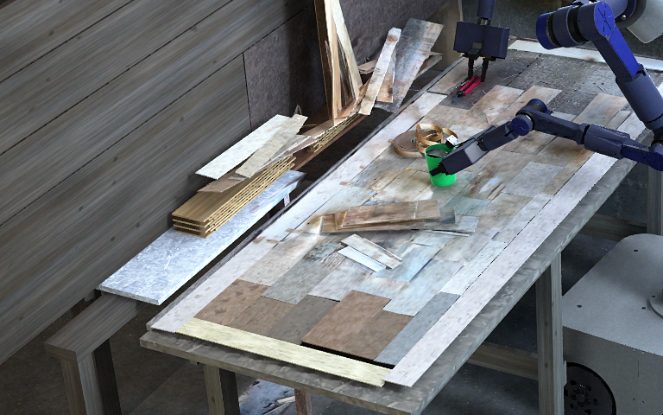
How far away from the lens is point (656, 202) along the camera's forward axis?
16.499 feet

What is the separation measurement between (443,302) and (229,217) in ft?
2.08

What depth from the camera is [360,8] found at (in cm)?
491.9

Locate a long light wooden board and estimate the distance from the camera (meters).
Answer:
[174, 318], 4.016 meters

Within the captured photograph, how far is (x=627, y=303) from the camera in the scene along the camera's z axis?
469.7cm

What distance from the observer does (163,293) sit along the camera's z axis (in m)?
4.04

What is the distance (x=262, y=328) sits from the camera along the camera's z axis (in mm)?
3948

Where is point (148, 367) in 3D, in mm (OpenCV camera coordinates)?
(-541, 470, 5182)

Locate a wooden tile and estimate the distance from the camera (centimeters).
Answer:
[450, 219], 428.6 centimeters

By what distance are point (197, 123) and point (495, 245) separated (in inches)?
31.16

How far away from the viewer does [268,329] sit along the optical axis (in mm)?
3943

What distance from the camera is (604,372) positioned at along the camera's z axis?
181.47 inches

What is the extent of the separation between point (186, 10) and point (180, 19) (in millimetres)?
30

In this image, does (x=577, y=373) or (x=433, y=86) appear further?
(x=433, y=86)

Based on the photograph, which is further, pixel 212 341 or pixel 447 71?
pixel 447 71

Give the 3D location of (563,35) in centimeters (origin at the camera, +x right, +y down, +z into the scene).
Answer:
(52.8, -39.3, 400.6)

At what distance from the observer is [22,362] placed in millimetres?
5258

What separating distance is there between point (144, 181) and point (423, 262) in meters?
0.69

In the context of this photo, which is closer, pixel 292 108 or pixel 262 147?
pixel 262 147
